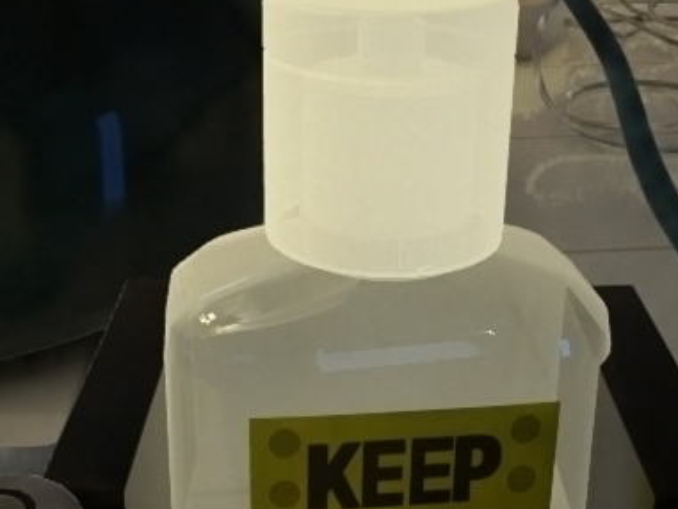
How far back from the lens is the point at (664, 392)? 9.6 cm
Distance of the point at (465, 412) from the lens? 9.7 cm
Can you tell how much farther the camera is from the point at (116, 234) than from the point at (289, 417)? 17.4 cm
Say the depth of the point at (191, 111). 27.9 cm
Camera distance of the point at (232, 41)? 29.2 cm
